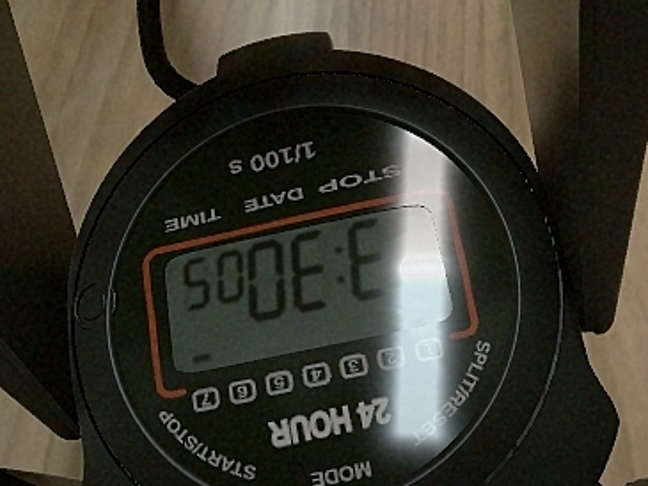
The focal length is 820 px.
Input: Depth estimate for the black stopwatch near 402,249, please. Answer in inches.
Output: 3.6
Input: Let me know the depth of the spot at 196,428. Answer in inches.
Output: 3.5
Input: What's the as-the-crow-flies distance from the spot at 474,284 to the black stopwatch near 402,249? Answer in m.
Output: 0.009
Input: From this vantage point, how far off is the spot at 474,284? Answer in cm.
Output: 8.8
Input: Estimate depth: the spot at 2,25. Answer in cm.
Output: 10.2
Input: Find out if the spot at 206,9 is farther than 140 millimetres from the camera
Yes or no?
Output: Yes.
